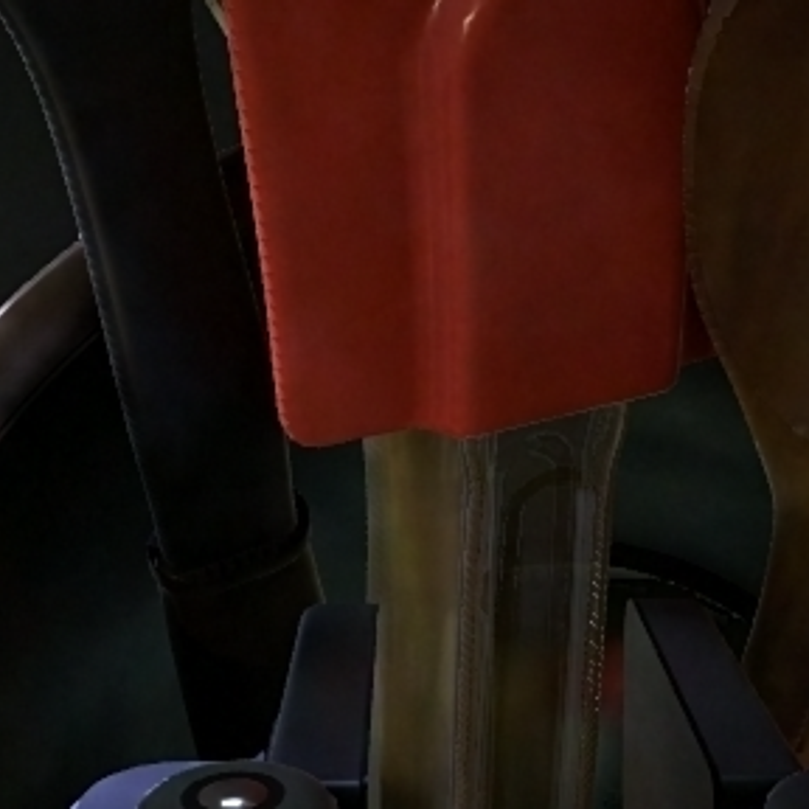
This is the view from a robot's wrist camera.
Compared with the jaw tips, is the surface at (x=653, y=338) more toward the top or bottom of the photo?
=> The surface at (x=653, y=338) is closer to the top edge than the jaw tips.
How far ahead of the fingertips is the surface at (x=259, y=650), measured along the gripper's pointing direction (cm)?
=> Around 3 cm forward.
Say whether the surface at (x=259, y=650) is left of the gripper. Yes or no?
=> Yes.
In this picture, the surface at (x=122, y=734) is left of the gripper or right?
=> Going by the photo, left.
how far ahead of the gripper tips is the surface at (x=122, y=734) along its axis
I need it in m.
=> Around 0.06 m forward.
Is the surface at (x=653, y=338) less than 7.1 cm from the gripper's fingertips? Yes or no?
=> Yes.
